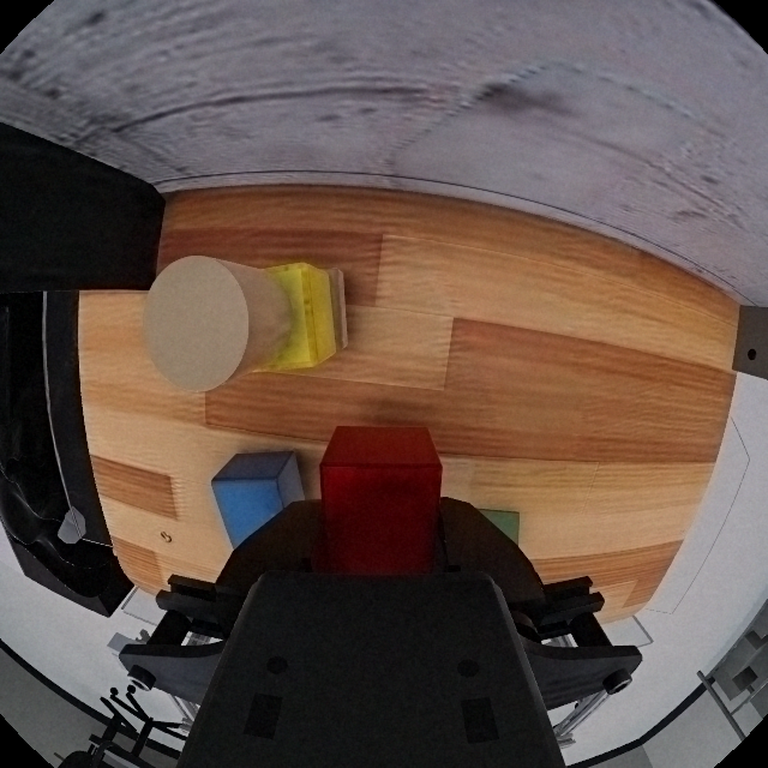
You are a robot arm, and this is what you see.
1. What translation, sideways and vertical only, points the jaws at the natural wood block @ (336, 276)? Tell me briefly.
Correction is 2 cm left and 8 cm up.
2. How much further along its pointing direction must the tool tip go to reach the level of the natural wood block @ (336, 276)? Tell me briefly.
I'd say 3 cm.
